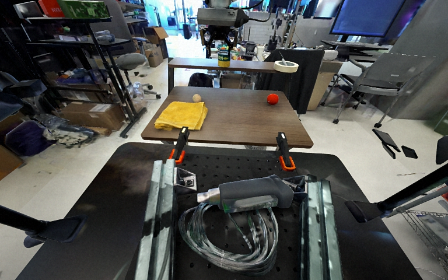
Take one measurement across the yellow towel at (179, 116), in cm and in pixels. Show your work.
Physical size ≈ 18.1 cm
Edge pixels: (159, 116), (205, 116)
Size in pixels = 205 − 159 = 46 px
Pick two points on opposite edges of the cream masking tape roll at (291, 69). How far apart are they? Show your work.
Physical size ≈ 10.8 cm
Edge pixels: (274, 65), (297, 68)
Size in pixels = √((297 − 274)² + (68 − 65)²) = 23 px
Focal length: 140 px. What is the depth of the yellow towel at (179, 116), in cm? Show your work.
Depth = focal length × physical size ÷ size in pixels = 140 × 18.1 ÷ 46 = 55.1 cm
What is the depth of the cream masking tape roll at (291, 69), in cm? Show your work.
Depth = focal length × physical size ÷ size in pixels = 140 × 10.8 ÷ 23 = 65.7 cm
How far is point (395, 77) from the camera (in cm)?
148.0
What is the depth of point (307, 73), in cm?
137.9
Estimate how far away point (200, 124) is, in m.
0.57
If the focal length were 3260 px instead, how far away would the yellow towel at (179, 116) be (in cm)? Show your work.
Depth = focal length × physical size ÷ size in pixels = 3260 × 18.1 ÷ 46 = 1282.7 cm
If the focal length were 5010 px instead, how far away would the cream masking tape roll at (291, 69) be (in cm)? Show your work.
Depth = focal length × physical size ÷ size in pixels = 5010 × 10.8 ÷ 23 = 2352.5 cm
